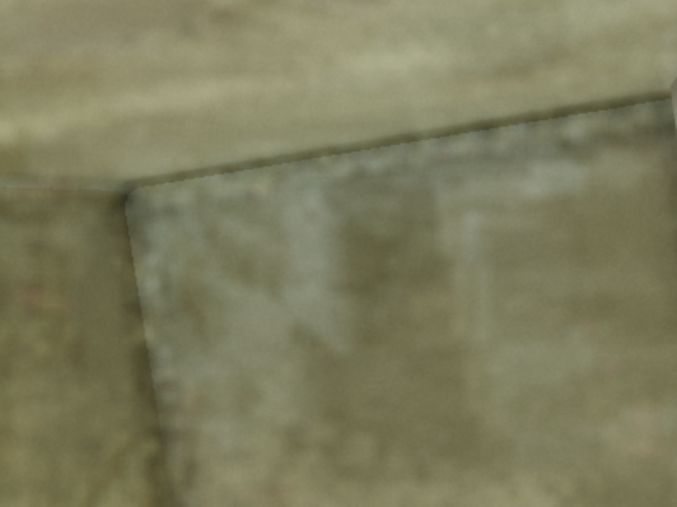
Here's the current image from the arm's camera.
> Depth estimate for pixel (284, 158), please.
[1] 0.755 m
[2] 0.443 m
2
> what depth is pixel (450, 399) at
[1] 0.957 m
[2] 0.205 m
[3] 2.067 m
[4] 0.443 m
4
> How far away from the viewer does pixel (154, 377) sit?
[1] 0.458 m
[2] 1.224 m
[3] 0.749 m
1
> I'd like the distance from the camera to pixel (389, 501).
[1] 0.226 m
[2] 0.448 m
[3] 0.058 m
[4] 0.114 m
2
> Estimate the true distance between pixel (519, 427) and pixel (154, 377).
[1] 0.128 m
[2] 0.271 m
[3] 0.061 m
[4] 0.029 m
1
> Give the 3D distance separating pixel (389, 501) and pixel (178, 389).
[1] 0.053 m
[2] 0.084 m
2
